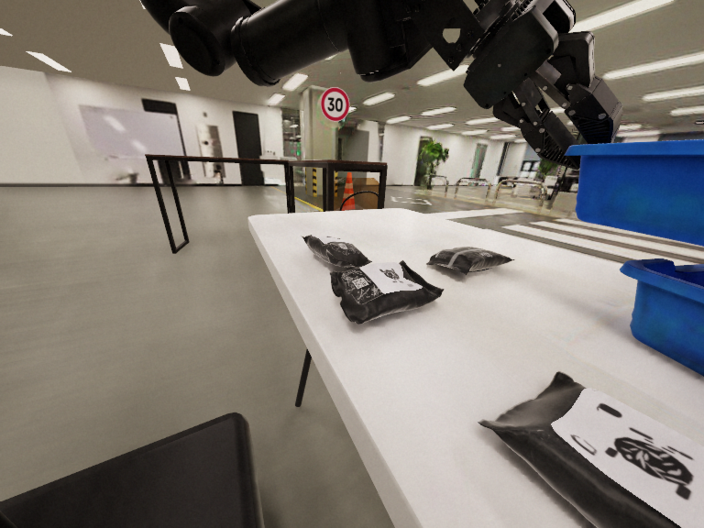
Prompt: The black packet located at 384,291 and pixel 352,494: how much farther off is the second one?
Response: 18.0 inches

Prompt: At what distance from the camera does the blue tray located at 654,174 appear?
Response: 7.9 inches

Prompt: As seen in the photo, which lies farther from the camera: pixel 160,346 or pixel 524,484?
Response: Pixel 160,346

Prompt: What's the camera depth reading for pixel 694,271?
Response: 10.1 inches

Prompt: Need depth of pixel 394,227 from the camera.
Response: 26.8 inches

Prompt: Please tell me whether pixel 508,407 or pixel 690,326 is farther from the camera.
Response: Pixel 690,326

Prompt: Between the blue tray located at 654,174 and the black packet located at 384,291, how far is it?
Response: 10.0 inches

